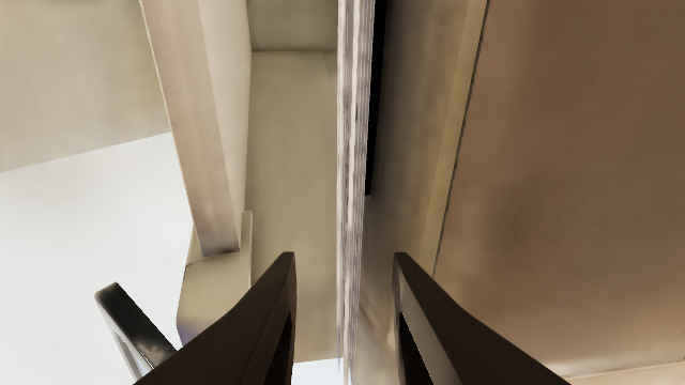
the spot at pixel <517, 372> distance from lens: 60 mm.
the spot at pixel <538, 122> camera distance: 117 mm.
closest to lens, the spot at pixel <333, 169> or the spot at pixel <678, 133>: The spot at pixel <678, 133>.
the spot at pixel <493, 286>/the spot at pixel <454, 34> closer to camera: The spot at pixel <454, 34>.
